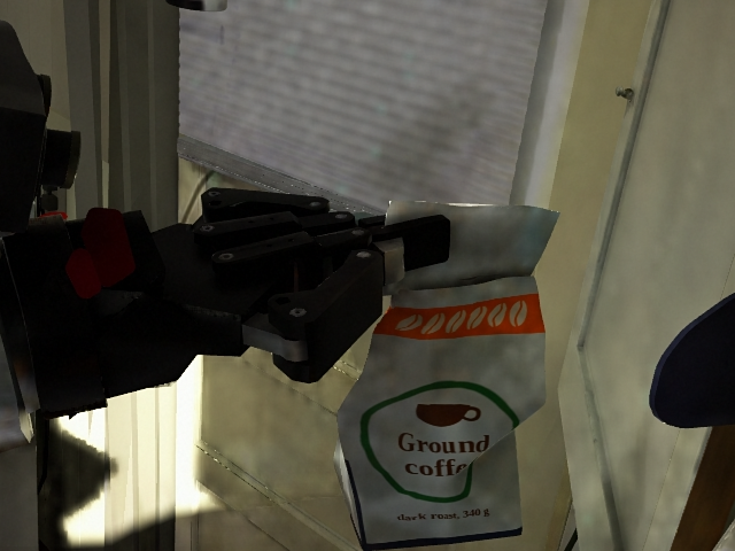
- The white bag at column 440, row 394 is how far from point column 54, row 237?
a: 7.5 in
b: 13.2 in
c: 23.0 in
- a
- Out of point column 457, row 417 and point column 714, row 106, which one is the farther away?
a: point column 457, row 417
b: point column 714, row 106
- b
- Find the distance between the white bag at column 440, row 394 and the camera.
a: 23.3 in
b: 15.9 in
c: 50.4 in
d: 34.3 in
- b
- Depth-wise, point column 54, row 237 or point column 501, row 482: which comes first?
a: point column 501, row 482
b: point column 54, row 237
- b
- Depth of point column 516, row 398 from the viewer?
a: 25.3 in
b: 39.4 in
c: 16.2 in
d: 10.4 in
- c
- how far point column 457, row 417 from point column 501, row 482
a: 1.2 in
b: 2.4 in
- b
